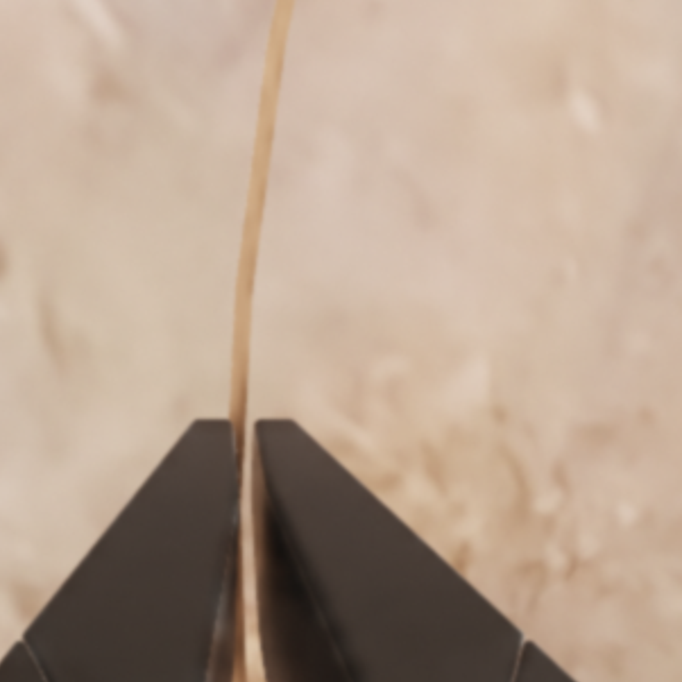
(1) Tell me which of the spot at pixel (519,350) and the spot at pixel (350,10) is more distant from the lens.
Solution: spot at pixel (519,350)
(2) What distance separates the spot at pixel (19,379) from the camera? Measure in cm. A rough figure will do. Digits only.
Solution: 21
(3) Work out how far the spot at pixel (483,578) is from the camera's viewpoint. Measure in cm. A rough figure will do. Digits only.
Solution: 24
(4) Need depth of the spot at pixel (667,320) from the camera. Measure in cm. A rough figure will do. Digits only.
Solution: 25
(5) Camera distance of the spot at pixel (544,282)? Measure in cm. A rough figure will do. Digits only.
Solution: 23
